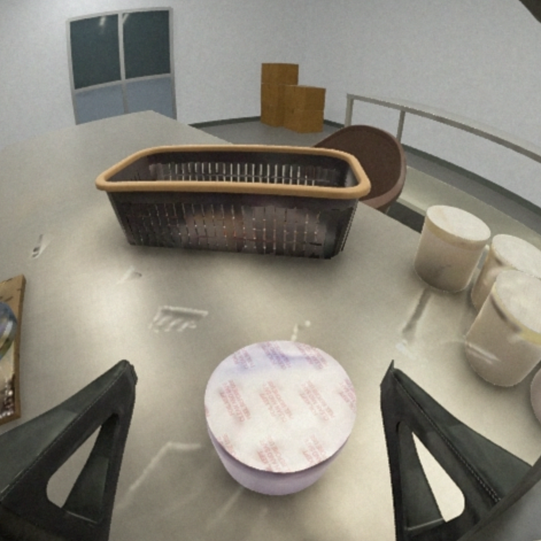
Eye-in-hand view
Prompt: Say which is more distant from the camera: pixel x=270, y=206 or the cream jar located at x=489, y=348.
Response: Pixel x=270, y=206.

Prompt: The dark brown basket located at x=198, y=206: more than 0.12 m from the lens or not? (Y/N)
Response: Y.

